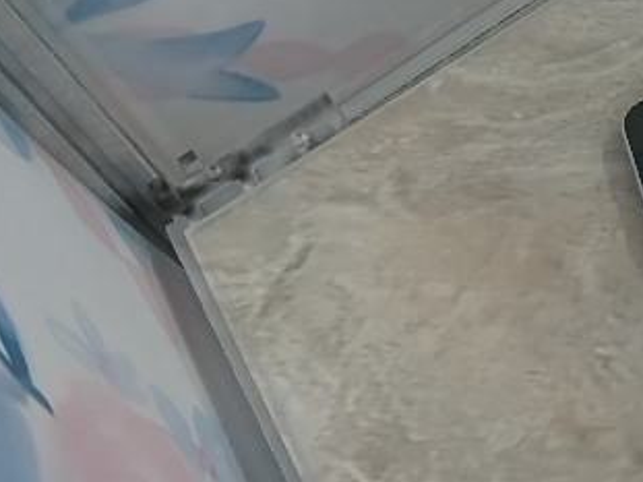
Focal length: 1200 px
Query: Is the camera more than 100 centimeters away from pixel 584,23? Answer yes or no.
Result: No
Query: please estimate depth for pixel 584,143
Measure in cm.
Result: 47.4 centimeters or so.
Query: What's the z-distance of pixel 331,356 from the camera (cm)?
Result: 46.8 centimeters, roughly.
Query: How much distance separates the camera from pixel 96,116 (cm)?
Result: 51.9 centimeters, roughly.
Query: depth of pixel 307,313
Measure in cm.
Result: Estimated at 48.3 centimeters.
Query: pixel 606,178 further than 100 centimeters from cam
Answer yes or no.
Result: No
